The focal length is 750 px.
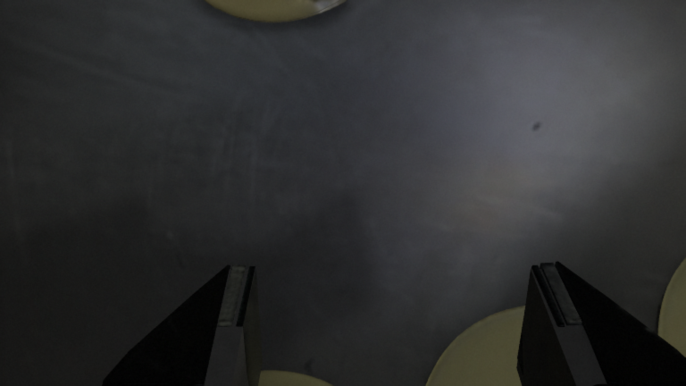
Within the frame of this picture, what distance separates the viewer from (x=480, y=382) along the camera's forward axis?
25.2 centimetres

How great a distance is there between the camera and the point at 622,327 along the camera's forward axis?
0.459 feet

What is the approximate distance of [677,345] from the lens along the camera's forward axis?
0.25 meters

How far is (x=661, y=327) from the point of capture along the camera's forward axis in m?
0.25

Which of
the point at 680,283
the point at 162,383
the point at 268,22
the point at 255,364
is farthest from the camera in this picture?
the point at 680,283

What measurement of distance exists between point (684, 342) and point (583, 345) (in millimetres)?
140

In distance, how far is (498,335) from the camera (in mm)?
250

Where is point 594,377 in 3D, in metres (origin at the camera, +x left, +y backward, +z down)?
(-0.043, -0.129, 0.032)

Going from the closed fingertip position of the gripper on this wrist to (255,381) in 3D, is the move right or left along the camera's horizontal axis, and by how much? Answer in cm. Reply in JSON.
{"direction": "left", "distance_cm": 2.9}

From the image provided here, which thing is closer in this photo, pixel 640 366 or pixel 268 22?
pixel 640 366

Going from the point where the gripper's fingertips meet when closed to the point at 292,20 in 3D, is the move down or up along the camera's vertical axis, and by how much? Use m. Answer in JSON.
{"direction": "up", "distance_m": 0.079}

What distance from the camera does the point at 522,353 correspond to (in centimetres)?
16.5

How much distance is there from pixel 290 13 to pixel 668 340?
16.6 centimetres

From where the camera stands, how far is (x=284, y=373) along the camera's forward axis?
0.810 feet

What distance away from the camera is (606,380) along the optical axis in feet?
0.42

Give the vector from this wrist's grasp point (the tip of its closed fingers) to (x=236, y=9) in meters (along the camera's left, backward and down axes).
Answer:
(0.043, -0.059, -0.081)

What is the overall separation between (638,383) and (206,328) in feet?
0.25

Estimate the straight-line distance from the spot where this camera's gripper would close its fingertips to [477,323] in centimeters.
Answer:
9.0

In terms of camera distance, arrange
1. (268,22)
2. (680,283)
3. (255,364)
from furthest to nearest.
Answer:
(680,283), (268,22), (255,364)

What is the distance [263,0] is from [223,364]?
0.13 metres

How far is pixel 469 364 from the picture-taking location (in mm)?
251

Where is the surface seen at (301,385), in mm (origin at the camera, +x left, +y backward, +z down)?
(14, -248, 64)

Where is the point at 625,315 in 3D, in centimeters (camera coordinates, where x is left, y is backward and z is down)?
(-5.4, -14.3, 2.3)

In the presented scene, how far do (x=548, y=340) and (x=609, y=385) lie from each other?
19 millimetres

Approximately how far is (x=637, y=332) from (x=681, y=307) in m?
0.13

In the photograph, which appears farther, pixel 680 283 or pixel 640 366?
pixel 680 283
